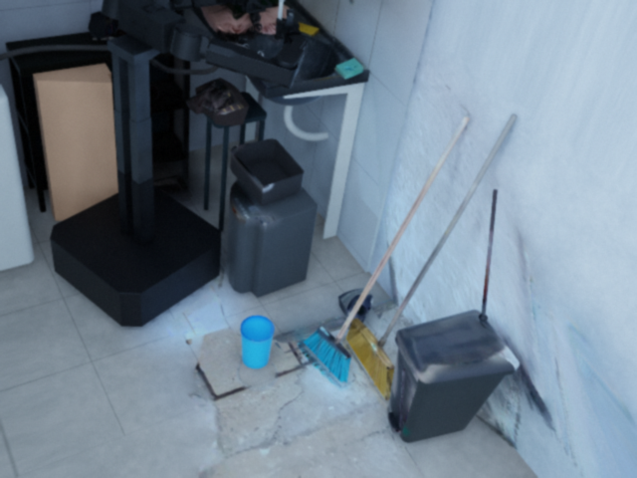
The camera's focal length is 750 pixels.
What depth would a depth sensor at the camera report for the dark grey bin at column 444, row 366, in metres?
2.74

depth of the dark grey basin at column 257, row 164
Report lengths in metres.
3.59

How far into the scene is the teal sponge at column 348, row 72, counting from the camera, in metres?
3.29

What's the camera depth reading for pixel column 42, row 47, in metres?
3.41

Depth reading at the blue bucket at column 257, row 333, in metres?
3.33

